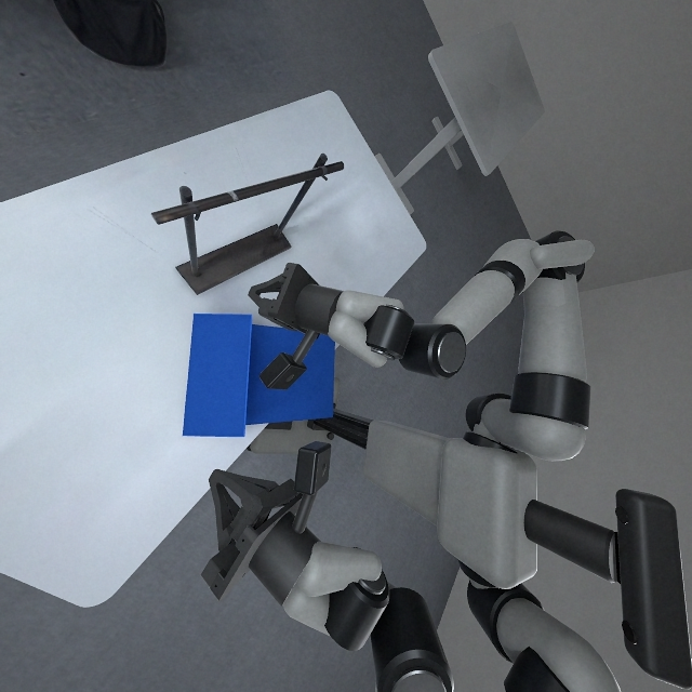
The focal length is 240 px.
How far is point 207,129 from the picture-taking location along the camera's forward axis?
1425 millimetres

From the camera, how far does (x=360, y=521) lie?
172.9 centimetres

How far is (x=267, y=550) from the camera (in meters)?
0.22

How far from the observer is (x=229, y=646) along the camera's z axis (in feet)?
4.14

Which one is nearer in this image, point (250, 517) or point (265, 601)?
point (250, 517)

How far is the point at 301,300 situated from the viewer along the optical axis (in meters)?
0.27

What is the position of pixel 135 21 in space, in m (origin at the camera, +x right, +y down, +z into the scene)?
(-1.010, -1.561, 1.136)

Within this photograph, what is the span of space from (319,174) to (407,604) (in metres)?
0.64

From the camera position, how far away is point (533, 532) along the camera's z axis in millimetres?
357

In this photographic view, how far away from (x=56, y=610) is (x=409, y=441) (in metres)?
1.64

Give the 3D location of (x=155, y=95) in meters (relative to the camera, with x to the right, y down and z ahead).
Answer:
(-1.053, -1.380, 1.304)

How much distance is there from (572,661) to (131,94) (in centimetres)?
240.5

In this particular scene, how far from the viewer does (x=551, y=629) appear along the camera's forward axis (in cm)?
30.5

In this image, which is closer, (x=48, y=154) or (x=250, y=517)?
(x=250, y=517)

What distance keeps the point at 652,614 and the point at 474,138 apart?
2112 mm

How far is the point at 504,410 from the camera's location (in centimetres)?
38.7

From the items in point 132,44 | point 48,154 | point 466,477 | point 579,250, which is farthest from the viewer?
point 132,44

